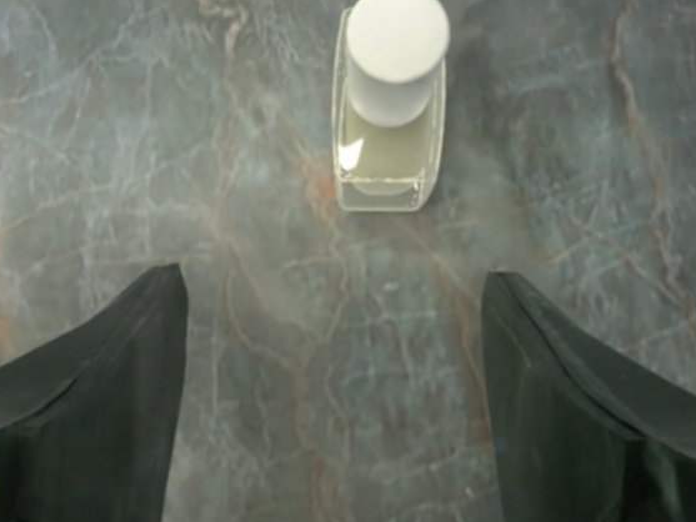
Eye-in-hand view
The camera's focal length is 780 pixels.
Looking through the camera, the white nail polish cap at (392, 81) is about 11 cm away.
The camera is separated from pixel (481, 445) by 17 cm.
From the viewpoint of this photo, pixel (492, 520) is 17 cm away.
